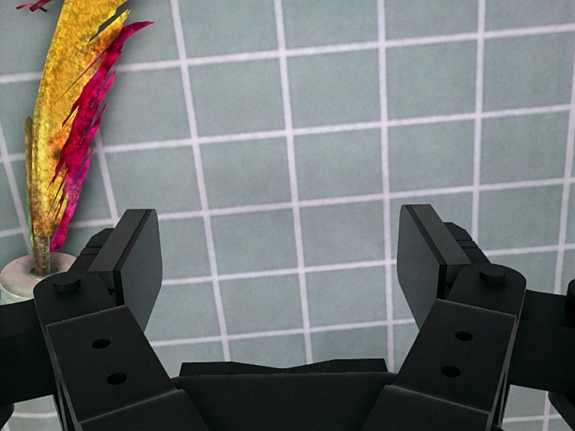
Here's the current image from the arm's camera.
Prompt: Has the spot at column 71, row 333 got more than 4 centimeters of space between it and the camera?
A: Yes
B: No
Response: A

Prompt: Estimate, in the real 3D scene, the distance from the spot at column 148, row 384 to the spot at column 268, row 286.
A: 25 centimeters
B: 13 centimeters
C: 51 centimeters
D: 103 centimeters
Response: A

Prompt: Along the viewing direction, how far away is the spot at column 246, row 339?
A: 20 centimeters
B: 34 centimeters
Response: B

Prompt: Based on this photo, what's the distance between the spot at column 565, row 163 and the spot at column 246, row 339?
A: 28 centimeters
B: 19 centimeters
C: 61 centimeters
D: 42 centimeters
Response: B

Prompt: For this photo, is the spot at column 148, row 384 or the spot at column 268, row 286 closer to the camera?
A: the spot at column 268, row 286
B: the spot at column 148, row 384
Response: B

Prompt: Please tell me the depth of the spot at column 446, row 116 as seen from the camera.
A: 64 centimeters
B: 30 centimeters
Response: B

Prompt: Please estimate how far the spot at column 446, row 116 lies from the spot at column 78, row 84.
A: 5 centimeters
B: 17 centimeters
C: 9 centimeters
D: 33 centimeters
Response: B

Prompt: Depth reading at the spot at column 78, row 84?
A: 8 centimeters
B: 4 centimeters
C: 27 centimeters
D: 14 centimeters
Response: C

